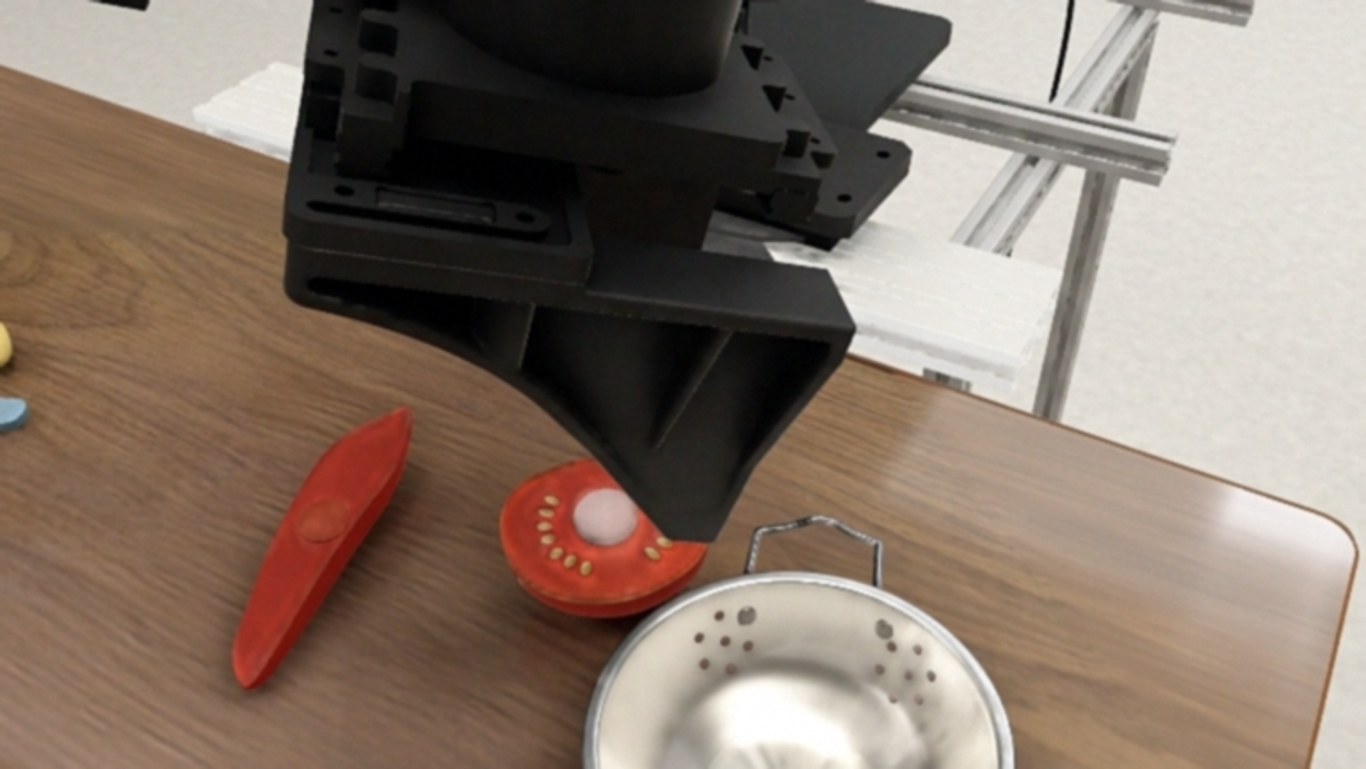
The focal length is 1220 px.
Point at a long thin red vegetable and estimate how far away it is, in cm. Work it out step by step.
Location: (322, 520)
Opposite edges: (233, 662), (402, 407)
Size in pixels = √((402 − 233)² + (662 − 407)²) = 306 px
Physical size ≈ 9.4 cm
Depth = focal length × physical size ÷ size in pixels = 1220 × 9.4 ÷ 306 = 37.5 cm
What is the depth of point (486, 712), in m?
0.332
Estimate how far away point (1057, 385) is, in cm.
91.5
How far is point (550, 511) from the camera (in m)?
0.347
